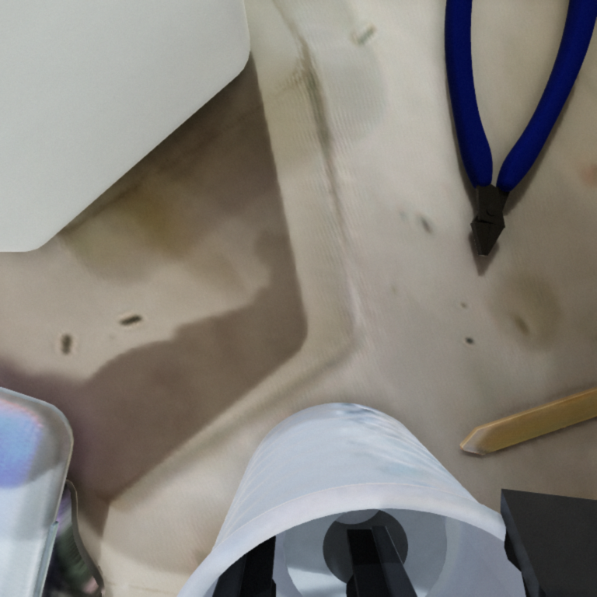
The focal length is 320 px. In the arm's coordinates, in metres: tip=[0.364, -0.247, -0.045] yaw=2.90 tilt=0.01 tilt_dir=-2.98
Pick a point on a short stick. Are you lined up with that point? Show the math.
Short stick: at (509, 434)
Spot straight below the gripper: (310, 547)
Offset right in the image ≈ 0.082 m
Offset up in the image ≈ 0.024 m
Image right, in the arm's axes = (cos(yaw), sin(yaw)) = (cos(2.90), sin(2.90)) = (-0.971, 0.239)
Image up, in the arm's axes = (-sin(yaw), cos(yaw)) = (-0.239, -0.971)
Move = offset right × image right + offset up × image up = 0.082 × (-0.971, 0.239) + 0.024 × (-0.239, -0.971) = (-0.085, -0.004) m
Target = tip + move = (0.364, -0.247) + (-0.085, -0.004) = (0.279, -0.251) m
Distance to move = √((-0.085)² + (-0.004)²) = 0.085 m
Lined up (within 0.02 m)? 0.085 ≥ 0.02, so no
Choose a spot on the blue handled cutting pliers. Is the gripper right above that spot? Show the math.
Blue handled cutting pliers: at (496, 200)
Spot straight below the gripper: (310, 547)
Offset right in the image ≈ 0.069 m
Offset up in the image ≈ 0.117 m
Image right, in the arm's axes = (cos(yaw), sin(yaw)) = (cos(2.90), sin(2.90)) = (-0.971, 0.239)
Image up, in the arm's axes = (-sin(yaw), cos(yaw)) = (-0.239, -0.971)
Move = offset right × image right + offset up × image up = 0.069 × (-0.971, 0.239) + 0.117 × (-0.239, -0.971) = (-0.095, -0.097) m
Target = tip + move = (0.364, -0.247) + (-0.095, -0.097) = (0.269, -0.344) m
Distance to move = √((-0.095)² + (-0.097)²) = 0.136 m
Lined up (within 0.02 m)? 0.136 ≥ 0.02, so no
